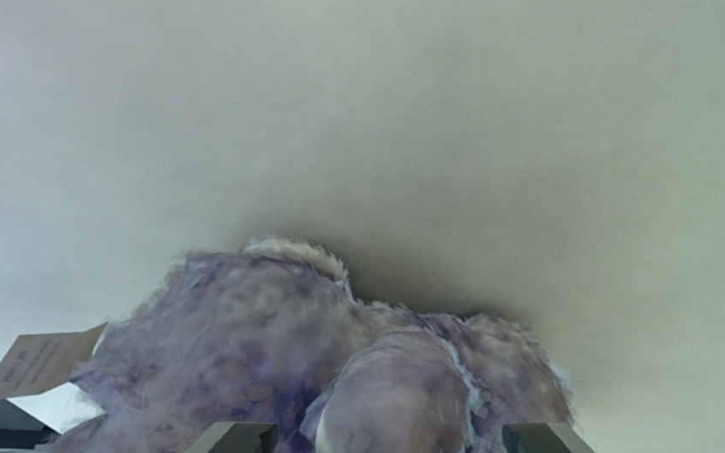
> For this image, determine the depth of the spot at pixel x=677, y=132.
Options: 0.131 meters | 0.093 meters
0.131 meters
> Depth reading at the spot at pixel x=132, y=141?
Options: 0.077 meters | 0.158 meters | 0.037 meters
0.158 meters
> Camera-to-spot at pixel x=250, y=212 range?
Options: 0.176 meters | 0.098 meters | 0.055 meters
0.176 meters
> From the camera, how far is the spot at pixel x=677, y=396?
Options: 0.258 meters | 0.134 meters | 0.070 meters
0.258 meters
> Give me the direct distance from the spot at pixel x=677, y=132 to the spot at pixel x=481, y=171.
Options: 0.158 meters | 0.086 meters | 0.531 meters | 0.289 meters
0.086 meters
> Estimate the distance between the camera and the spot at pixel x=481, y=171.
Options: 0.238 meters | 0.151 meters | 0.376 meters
0.151 meters
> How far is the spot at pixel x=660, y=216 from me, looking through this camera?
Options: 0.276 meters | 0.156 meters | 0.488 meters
0.156 meters
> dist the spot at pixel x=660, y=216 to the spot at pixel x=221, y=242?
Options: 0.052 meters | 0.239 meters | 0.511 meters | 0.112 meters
0.239 meters
